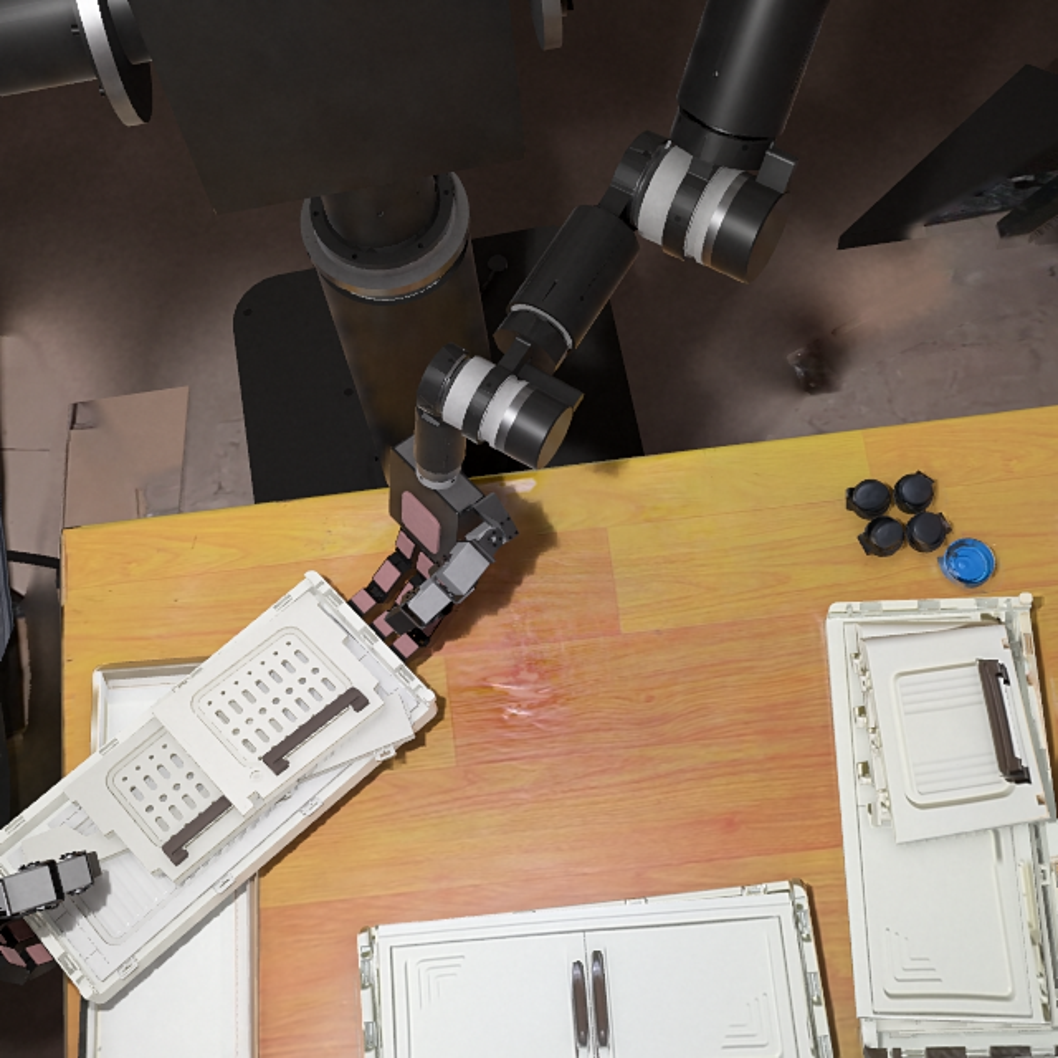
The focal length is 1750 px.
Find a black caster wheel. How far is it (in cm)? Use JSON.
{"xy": [918, 531], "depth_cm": 202.7}
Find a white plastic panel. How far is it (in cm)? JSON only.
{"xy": [949, 898], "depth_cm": 184.2}
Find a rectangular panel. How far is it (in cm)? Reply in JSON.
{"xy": [812, 967], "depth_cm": 182.9}
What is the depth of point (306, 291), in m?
2.501
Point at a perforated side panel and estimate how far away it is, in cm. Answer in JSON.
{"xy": [179, 708], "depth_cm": 191.5}
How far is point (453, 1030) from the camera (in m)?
1.819
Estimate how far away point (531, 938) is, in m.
1.852
